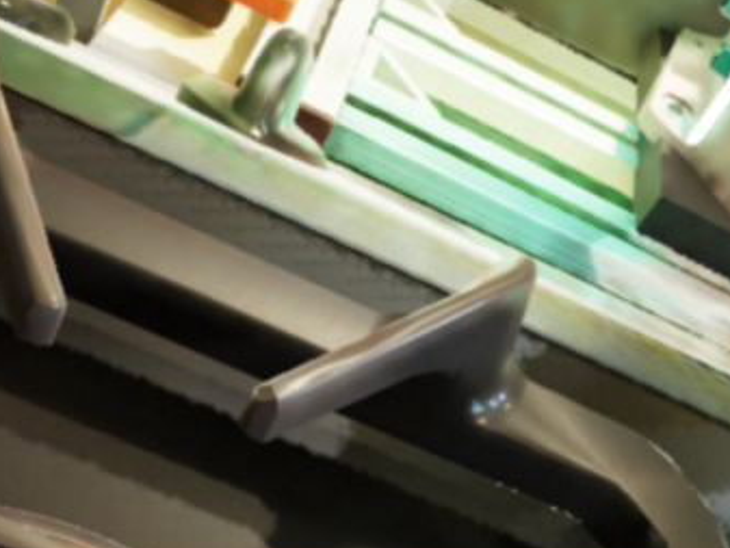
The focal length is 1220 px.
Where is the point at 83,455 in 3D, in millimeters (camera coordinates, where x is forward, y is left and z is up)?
(217, 48, -31)

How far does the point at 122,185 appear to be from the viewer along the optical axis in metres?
0.272

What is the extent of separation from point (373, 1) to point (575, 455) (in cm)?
33.0

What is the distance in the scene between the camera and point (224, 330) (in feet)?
0.724

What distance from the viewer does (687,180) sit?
1.593 feet

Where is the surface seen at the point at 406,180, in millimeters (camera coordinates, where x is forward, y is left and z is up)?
(453, -15, 35)

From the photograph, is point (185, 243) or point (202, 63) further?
point (202, 63)

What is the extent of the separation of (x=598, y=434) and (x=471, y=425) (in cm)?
2.8

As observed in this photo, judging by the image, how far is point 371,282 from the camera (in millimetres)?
284

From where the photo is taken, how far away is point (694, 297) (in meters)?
0.463

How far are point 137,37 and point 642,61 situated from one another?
9.77 inches

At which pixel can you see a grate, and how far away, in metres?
(102, 256), 0.216 metres

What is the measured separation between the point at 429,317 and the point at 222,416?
2.49 inches

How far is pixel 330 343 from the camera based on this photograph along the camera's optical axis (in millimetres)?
223

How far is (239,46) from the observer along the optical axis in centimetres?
52.4

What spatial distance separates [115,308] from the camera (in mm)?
221
